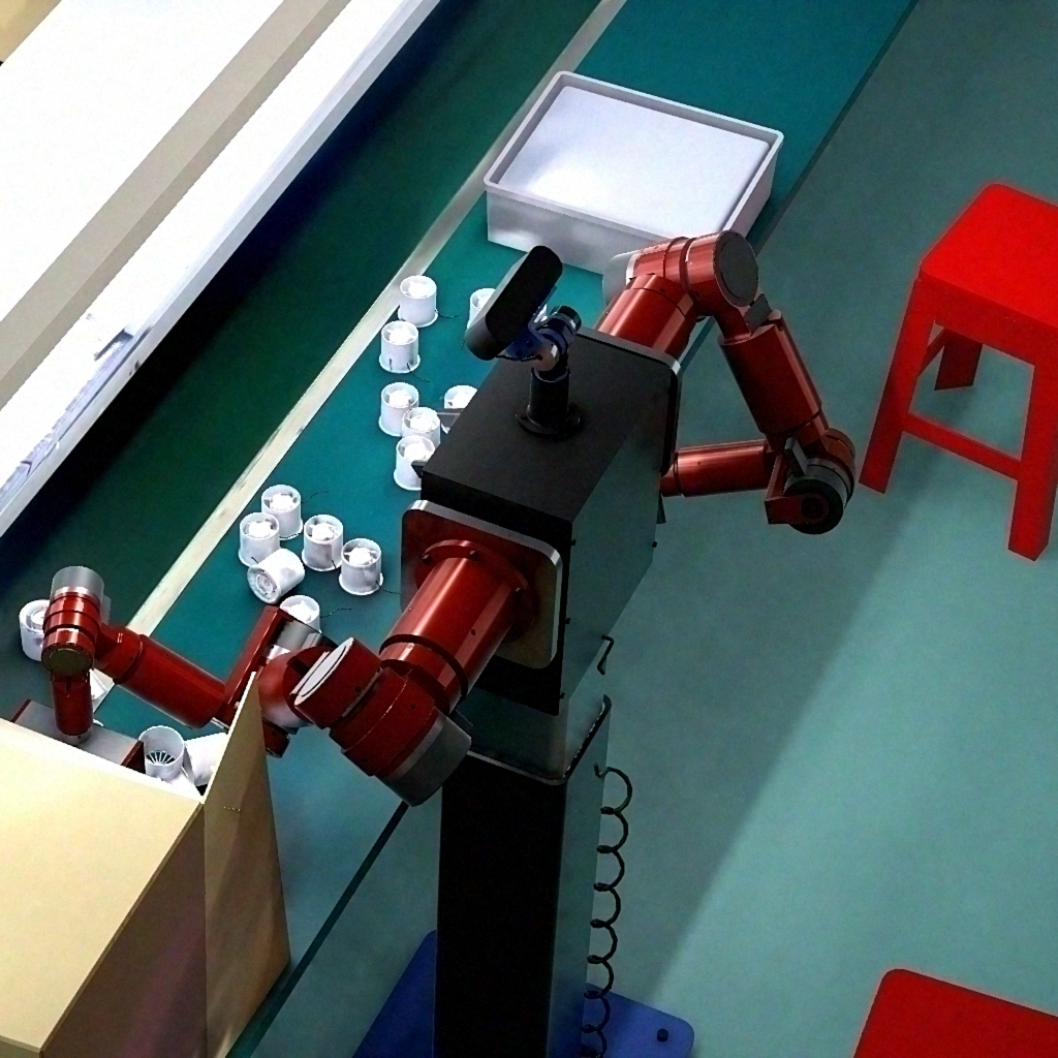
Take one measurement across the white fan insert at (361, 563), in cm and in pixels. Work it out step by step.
Actual size ≈ 7.3 cm
Endpoints: (361, 538), (361, 594)
Apparent size = 594 - 538 = 56 px
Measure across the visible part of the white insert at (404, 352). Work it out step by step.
Actual size ≈ 5.8 cm
Endpoints: (379, 358), (418, 350)
Apparent size = √((418 - 379)² + (358 - 350)²) = 40 px
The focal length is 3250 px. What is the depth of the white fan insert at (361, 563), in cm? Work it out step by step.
Distance from the camera = focal length · actual size / apparent size = 3250 · 7.3 / 56 = 423.7 cm
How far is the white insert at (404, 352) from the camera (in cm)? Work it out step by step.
Distance from the camera = focal length · actual size / apparent size = 3250 · 5.8 / 40 = 471.2 cm
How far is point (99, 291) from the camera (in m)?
3.253
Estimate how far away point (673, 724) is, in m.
5.060
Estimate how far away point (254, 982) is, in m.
3.702
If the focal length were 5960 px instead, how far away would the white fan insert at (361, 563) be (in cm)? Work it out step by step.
Distance from the camera = focal length · actual size / apparent size = 5960 · 7.3 / 56 = 776.9 cm
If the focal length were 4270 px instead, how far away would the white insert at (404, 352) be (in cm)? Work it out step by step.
Distance from the camera = focal length · actual size / apparent size = 4270 · 5.8 / 40 = 619.1 cm
